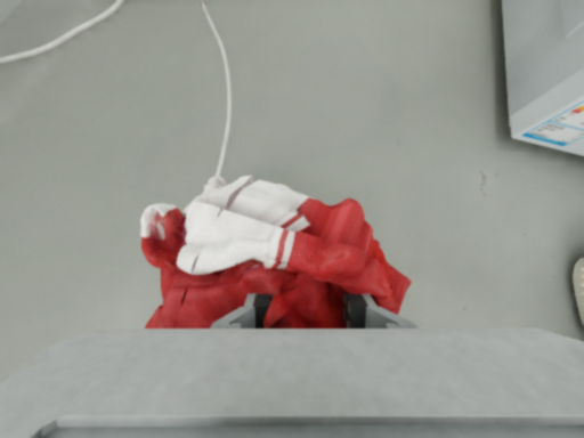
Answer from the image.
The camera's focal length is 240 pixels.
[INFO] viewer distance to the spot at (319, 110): 0.388 m
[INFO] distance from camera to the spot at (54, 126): 0.338 m
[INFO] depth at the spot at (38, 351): 0.264 m
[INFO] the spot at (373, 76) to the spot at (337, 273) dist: 0.410 m
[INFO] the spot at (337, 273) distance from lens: 0.137 m
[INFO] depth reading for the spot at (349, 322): 0.135 m
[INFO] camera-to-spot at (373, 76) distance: 0.418 m
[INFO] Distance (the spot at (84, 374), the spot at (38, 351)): 0.300 m
